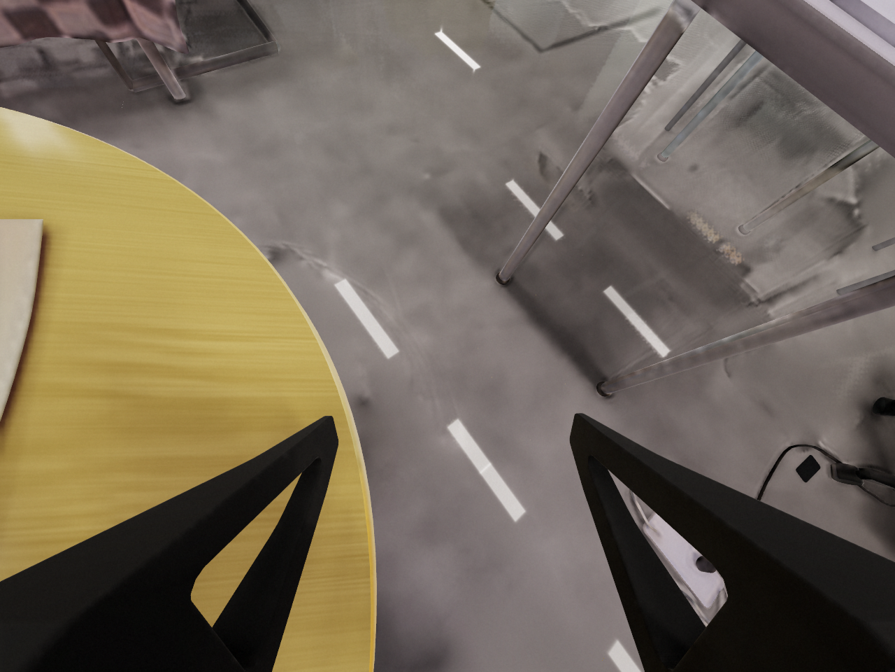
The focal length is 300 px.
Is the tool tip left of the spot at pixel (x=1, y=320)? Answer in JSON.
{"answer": false}
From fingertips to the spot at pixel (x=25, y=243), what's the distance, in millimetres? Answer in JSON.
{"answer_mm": 245}
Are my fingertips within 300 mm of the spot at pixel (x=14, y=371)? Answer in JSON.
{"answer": true}
